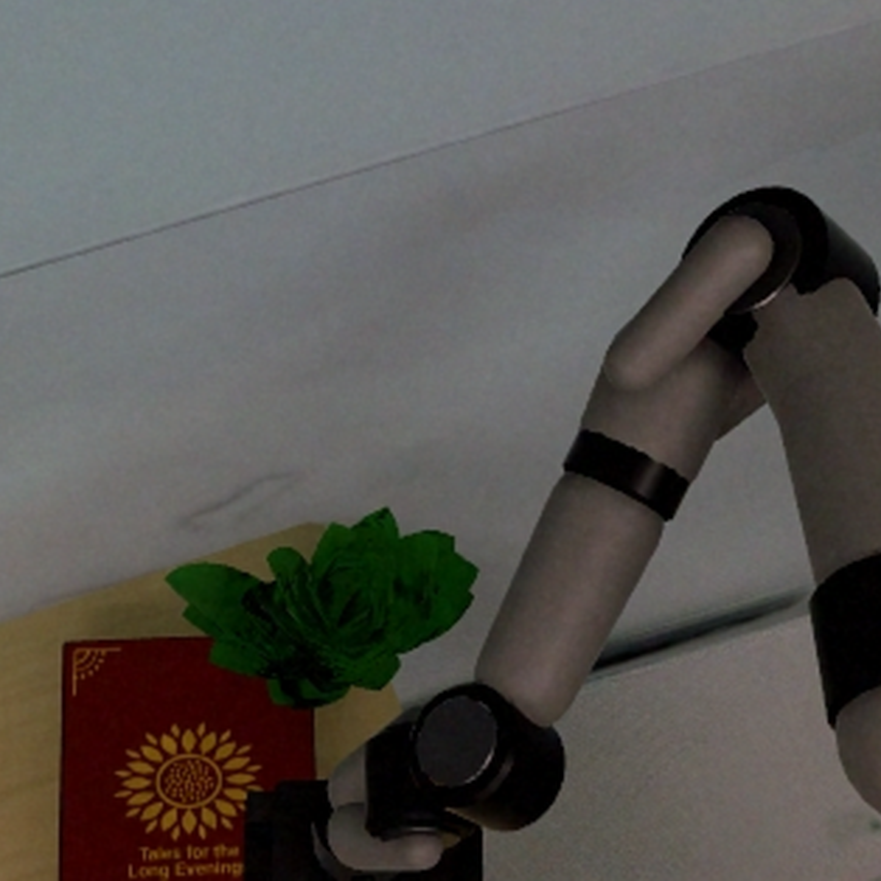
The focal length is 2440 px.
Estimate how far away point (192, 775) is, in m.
1.634
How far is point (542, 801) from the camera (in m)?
1.234
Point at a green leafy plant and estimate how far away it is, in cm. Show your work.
Location: (366, 593)
Edge pixels: (210, 648), (479, 570)
Apparent size = √((479 - 210)² + (648 - 570)²) = 280 px
Physical size ≈ 18.7 cm
Depth = focal length × physical size / apparent size = 2440 × 18.7 / 280 = 163.0 cm
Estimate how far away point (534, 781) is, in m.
1.223
